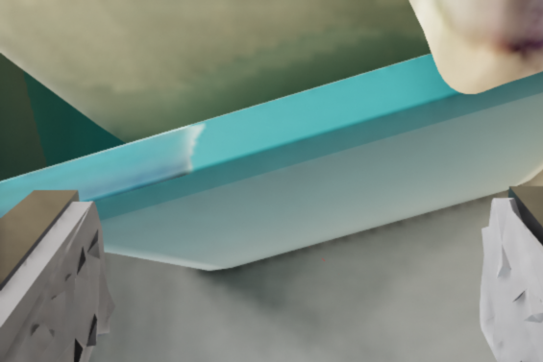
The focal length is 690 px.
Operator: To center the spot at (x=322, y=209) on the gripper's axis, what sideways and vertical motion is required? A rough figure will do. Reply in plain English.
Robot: It's 1 inch right and 6 inches down in the gripper's frame.
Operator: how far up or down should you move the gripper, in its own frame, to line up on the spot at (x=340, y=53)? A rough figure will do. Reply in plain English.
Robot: Go 1 inch down.
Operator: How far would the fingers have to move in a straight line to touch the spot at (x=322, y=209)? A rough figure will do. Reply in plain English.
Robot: Something like 17 inches.
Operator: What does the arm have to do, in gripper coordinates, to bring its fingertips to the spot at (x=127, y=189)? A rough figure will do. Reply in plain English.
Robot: In gripper coordinates, the offset from the fingertips to the spot at (x=127, y=189) is 3 inches left, 3 inches down and 8 inches forward.
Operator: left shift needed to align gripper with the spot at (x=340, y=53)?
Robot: No
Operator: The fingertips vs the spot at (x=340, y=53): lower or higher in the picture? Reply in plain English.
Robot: The fingertips are lower in the picture.
